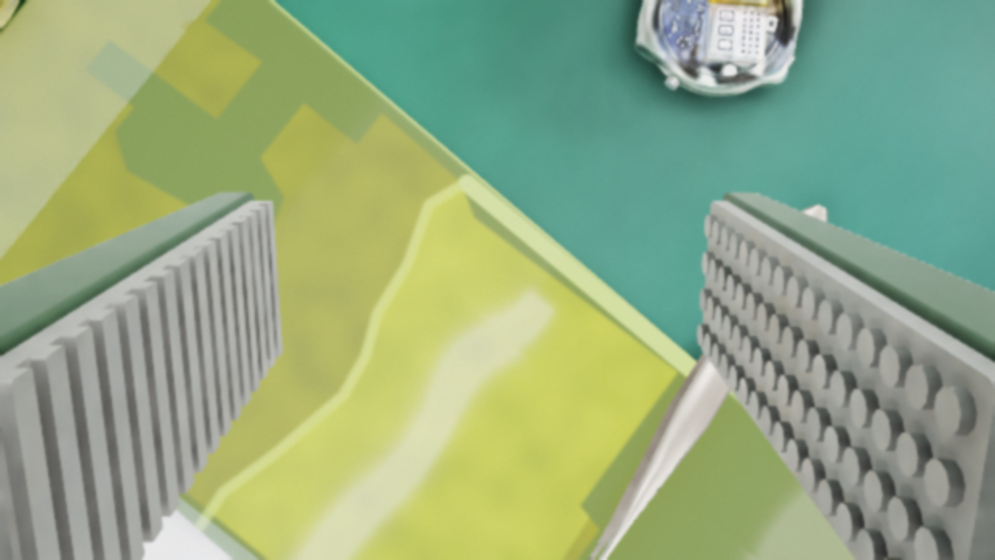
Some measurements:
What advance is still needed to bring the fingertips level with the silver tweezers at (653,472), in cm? 9.7
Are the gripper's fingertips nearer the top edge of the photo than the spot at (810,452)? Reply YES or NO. YES
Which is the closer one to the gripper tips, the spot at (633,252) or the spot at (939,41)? spot at (633,252)
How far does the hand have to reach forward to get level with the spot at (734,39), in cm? 13.8
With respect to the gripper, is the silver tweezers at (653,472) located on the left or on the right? right
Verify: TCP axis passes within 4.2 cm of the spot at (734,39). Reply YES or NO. NO
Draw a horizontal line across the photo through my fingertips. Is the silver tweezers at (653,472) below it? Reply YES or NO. YES
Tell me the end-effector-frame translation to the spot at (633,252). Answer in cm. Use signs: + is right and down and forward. [4.4, 2.8, 12.9]
